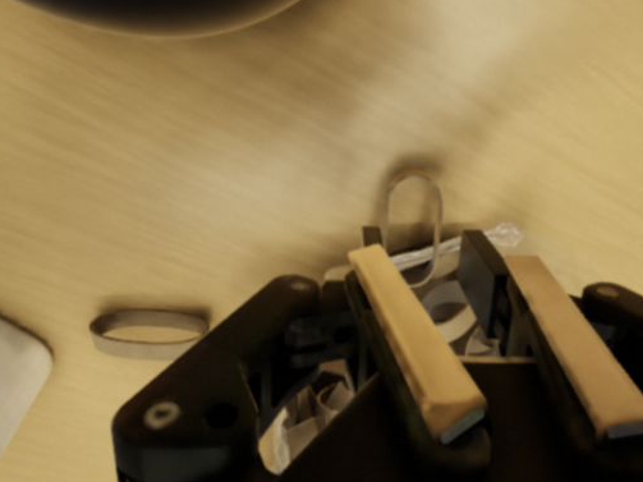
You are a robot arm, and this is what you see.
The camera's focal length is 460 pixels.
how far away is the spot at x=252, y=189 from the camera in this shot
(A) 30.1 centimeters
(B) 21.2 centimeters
B
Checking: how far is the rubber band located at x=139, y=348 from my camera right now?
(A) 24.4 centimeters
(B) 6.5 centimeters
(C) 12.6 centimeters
A
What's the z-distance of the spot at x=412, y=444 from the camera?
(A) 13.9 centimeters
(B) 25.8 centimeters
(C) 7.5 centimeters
C
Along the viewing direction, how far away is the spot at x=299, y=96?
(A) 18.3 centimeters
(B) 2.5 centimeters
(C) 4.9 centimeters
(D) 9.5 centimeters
A
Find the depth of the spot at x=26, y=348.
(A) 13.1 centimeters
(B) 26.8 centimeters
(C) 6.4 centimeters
B
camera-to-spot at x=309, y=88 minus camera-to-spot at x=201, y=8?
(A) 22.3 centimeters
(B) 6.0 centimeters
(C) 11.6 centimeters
B
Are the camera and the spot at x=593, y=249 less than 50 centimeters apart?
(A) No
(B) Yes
B
